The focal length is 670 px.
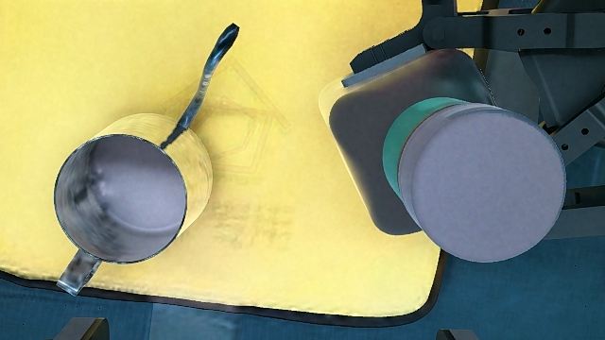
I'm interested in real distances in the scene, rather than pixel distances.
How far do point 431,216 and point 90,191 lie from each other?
0.891ft

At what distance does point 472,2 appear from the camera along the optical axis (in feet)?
1.260

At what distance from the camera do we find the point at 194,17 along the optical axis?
381mm

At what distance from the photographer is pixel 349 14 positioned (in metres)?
0.383

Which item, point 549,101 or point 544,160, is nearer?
point 544,160

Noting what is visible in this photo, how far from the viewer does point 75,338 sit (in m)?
0.129

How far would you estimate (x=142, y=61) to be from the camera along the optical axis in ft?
1.259

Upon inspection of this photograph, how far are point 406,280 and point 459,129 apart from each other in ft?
0.849

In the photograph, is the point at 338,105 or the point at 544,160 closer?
the point at 544,160

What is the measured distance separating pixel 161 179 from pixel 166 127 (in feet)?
0.153

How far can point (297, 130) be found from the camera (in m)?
0.392

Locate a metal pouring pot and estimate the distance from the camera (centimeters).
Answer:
[96, 188], 39.1 centimeters

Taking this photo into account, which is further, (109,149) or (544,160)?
(109,149)

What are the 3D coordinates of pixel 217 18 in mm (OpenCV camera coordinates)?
(-48, -87, 382)

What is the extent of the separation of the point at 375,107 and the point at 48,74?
23.2 cm

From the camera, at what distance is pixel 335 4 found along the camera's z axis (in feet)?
1.254

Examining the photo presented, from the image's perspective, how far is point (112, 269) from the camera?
0.400 meters

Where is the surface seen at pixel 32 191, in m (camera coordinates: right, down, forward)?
(-0.158, 0.012, 0.391)
